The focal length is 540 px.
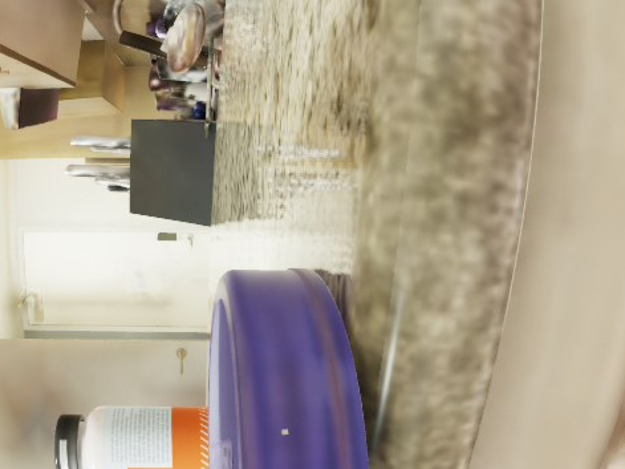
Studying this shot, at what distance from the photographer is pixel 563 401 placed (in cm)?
13.3

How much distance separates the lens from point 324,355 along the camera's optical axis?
0.337ft

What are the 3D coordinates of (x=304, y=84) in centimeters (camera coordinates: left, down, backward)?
(0.2, -4.5, -15.6)

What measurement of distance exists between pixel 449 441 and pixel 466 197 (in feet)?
0.16

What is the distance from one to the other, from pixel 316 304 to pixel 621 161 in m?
0.09

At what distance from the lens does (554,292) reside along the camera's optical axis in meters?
0.12

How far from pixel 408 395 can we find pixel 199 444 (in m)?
0.20

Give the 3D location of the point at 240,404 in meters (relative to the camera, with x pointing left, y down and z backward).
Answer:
(0.013, 0.031, -0.093)

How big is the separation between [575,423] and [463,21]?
0.375ft

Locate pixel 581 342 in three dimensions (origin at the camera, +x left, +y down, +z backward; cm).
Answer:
(-7.3, 2.7, -13.0)

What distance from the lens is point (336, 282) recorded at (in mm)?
117

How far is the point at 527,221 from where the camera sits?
11.8cm

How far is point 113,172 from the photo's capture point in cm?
66.3

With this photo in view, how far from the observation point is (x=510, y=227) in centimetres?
9.6

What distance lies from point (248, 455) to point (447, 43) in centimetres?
8.0

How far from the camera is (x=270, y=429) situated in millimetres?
90

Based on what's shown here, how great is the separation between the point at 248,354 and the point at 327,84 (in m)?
0.07

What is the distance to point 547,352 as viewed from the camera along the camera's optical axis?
12.8cm
